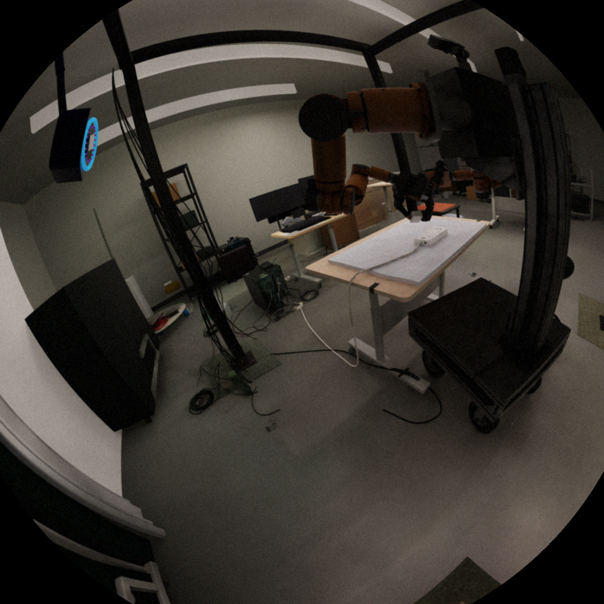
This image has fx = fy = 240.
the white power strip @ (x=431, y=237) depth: 94.0 cm
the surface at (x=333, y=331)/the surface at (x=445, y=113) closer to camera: The surface at (x=445, y=113)
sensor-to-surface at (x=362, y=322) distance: 172.5 cm
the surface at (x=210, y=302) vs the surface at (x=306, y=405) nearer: The surface at (x=306, y=405)
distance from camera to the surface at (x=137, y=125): 86.0 cm
